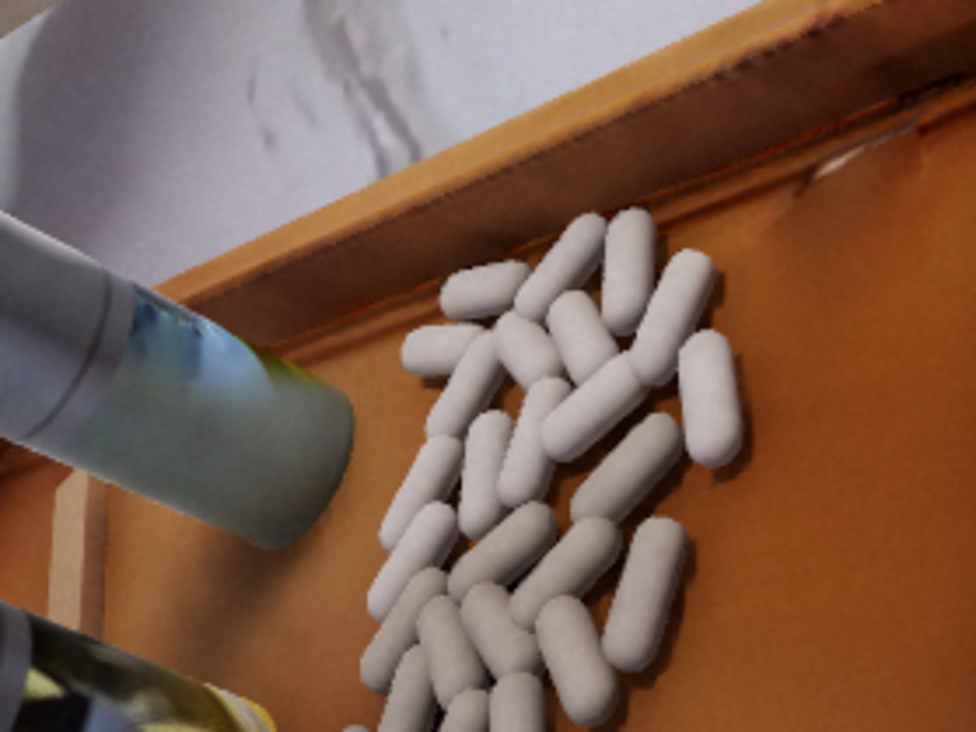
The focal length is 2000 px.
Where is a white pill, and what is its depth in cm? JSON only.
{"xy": [652, 541], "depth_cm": 23.8}
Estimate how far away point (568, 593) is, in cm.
24.8
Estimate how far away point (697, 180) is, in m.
0.274
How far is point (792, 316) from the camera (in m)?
0.246
